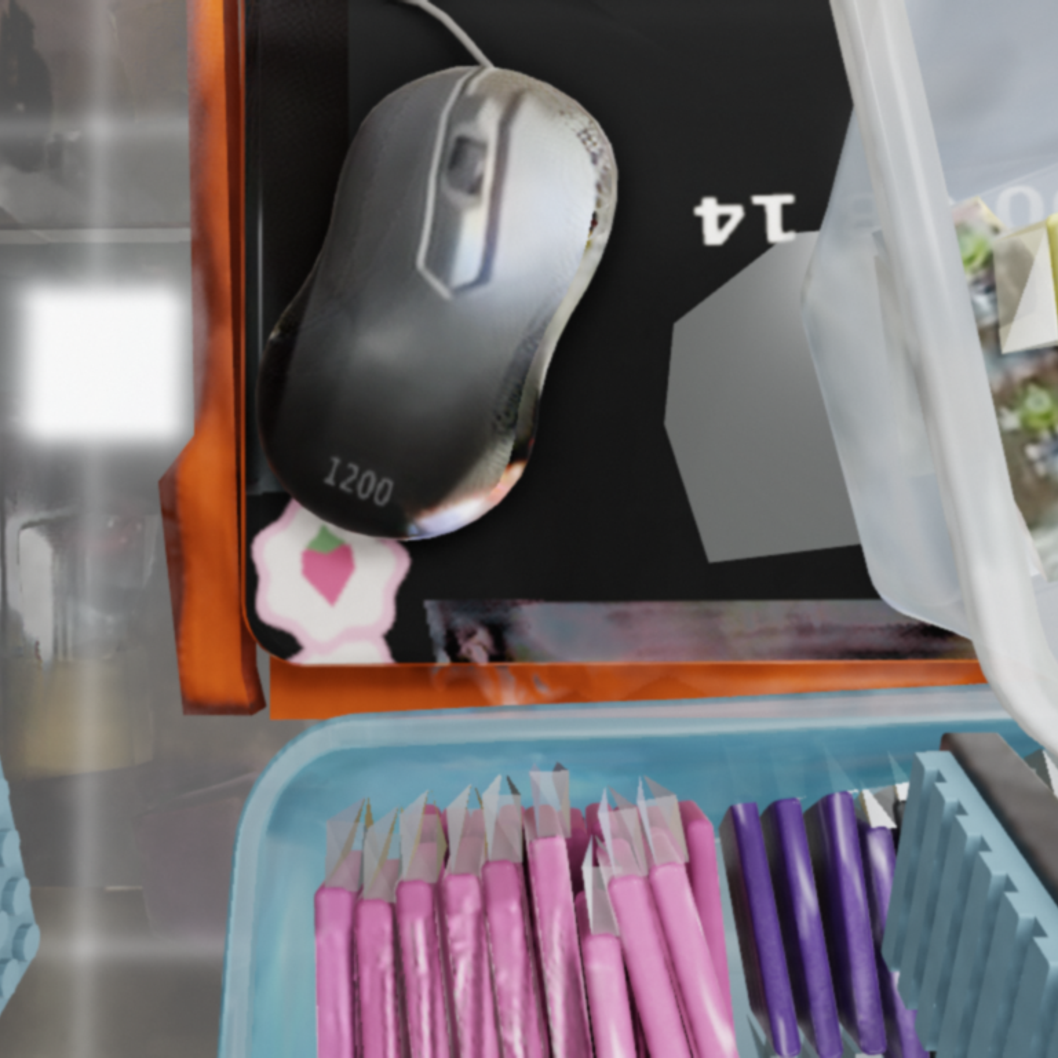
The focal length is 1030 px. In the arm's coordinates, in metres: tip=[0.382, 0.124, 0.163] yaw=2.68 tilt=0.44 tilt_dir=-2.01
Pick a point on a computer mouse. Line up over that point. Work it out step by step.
Computer mouse: at (445, 390)
Going straight down, the gripper lands at: (504, 664)
Gap right in the image: about -0.013 m
Gap up in the image: about 0.067 m
Image right, in the arm's axes = (cos(yaw), sin(yaw)) = (cos(2.68), sin(2.68)) = (-0.895, 0.445)
Image up, in the arm's axes = (-sin(yaw), cos(yaw)) = (-0.445, -0.895)
Move = gap right * image right + gap up * image up = -0.013 * (-0.895, 0.445) + 0.067 * (-0.445, -0.895) = (-0.018, -0.066) m
Target = tip + move = (0.382, 0.124) + (-0.018, -0.066) = (0.364, 0.058) m
Distance to move = sqrt((-0.018)^2 + (-0.066)^2) = 0.068 m
Already lined up (within 0.02 m)? 0.068 >= 0.02, so no
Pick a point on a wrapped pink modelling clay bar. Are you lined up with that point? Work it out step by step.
Wrapped pink modelling clay bar: at (648, 907)
Going straight down, the gripper lands at: (504, 664)
Gap right in the image: about 0.029 m
Gap up in the image: about -0.043 m
Image right, in the arm's axes = (cos(yaw), sin(yaw)) = (cos(2.68), sin(2.68)) = (-0.895, 0.445)
Image up, in the arm's axes = (-sin(yaw), cos(yaw)) = (-0.445, -0.895)
Move = gap right * image right + gap up * image up = 0.029 * (-0.895, 0.445) + (-0.043) * (-0.445, -0.895) = (-0.007, 0.051) m
Target = tip + move = (0.382, 0.124) + (-0.007, 0.051) = (0.375, 0.175) m
Distance to move = sqrt((-0.007)^2 + 0.051^2) = 0.051 m
Lined up (within 0.02 m)? 0.051 >= 0.02, so no
